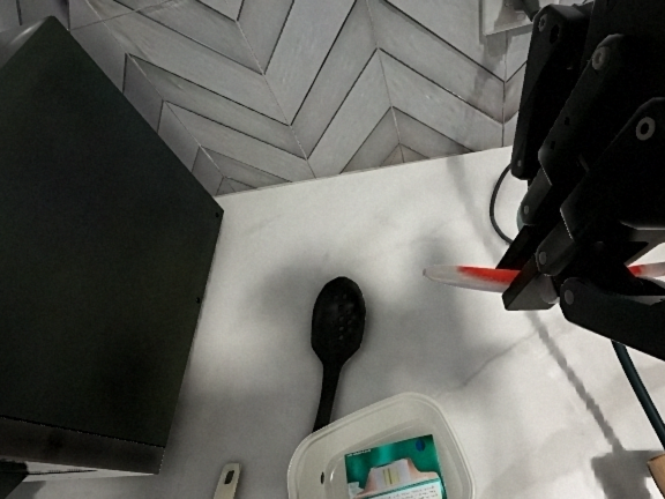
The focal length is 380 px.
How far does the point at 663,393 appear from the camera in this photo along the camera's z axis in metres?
0.329

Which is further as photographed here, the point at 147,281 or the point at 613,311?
the point at 147,281

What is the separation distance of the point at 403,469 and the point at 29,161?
43.1 cm

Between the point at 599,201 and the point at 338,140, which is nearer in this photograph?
the point at 599,201

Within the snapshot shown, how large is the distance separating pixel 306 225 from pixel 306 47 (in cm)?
24.3

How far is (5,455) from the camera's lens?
0.985ft

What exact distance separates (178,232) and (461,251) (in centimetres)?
37.0

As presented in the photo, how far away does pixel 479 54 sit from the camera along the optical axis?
44.5 centimetres

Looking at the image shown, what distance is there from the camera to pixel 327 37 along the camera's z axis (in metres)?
0.448

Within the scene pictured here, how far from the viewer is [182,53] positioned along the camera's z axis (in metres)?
0.482

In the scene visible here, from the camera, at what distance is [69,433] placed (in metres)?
0.346

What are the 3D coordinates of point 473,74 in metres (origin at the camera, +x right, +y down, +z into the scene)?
(0.180, -0.221, 0.468)

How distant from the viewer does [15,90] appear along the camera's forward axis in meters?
0.351

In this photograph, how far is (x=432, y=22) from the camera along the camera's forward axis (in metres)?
0.421

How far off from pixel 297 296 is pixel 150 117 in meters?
0.330

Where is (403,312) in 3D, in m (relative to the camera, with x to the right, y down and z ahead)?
(0.088, 0.077, 0.460)

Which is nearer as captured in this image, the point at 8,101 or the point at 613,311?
the point at 613,311
